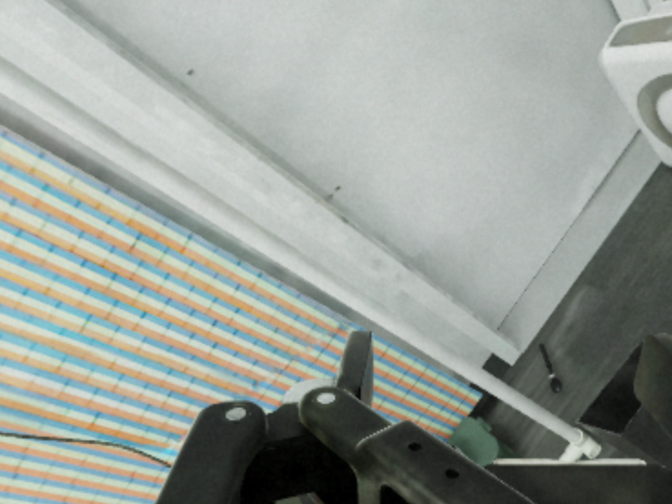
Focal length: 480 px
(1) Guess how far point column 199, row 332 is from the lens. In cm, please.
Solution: Somewhere near 94.3 cm.
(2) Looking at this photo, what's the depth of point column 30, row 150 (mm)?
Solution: Point column 30, row 150 sits about 802 mm away.
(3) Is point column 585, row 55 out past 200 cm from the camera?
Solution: No
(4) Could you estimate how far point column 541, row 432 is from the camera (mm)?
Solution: 1177 mm from the camera.
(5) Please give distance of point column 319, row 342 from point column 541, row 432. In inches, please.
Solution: Just about 26.6 in.
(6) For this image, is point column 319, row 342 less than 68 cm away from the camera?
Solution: No
